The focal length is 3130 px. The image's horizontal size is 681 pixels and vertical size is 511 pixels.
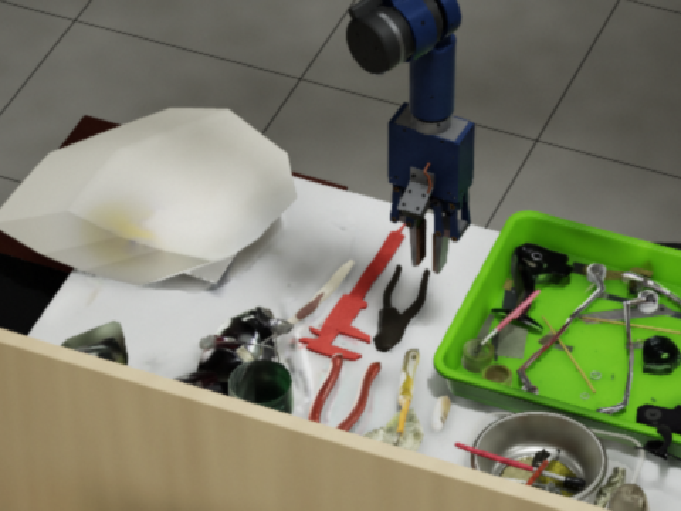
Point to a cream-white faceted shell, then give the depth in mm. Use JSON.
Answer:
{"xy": [131, 212], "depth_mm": 3496}

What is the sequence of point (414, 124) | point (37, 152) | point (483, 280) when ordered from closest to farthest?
point (414, 124) < point (483, 280) < point (37, 152)

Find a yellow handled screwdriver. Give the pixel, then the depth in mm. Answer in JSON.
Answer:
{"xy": [409, 385], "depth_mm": 3347}

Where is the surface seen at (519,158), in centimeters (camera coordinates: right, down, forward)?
(27.7, -15.0, 482.9)

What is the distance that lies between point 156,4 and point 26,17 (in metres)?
0.21

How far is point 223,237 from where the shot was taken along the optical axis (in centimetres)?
346.4

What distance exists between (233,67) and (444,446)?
1.79 meters

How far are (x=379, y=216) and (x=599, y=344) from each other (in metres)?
0.33

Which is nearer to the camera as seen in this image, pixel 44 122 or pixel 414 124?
pixel 414 124

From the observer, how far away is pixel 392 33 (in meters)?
3.08

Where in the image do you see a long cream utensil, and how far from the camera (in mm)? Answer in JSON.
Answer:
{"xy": [335, 281], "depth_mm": 3493}

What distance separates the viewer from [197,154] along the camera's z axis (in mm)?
3575

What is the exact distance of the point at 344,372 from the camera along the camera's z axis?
3.39 metres

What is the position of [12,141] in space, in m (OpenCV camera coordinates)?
(-0.511, -0.178, 4.859)

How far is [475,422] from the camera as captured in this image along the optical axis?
333.5 centimetres

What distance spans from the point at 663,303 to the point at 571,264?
0.12 m

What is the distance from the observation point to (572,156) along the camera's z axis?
190.21 inches

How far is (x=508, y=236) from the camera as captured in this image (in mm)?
3496

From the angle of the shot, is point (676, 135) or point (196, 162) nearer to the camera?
point (196, 162)

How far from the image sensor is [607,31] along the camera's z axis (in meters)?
5.07
